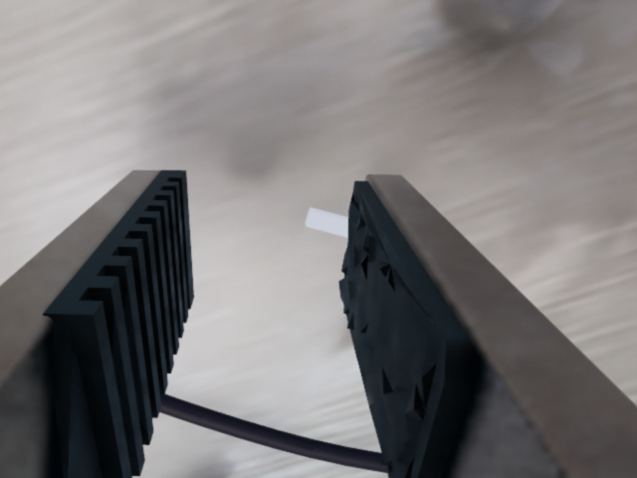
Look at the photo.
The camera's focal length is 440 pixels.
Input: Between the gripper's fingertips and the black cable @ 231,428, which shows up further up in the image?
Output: the gripper's fingertips
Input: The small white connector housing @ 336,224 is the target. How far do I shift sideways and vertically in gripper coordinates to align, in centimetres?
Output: right 1.8 centimeters and down 1.3 centimeters
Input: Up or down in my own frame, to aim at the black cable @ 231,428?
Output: down
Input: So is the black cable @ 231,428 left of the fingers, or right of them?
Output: left
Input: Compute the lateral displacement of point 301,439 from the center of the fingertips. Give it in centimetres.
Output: right 1.1 centimeters
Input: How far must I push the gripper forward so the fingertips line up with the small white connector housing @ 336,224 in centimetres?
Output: approximately 3.8 centimeters
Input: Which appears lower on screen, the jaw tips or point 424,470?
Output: point 424,470
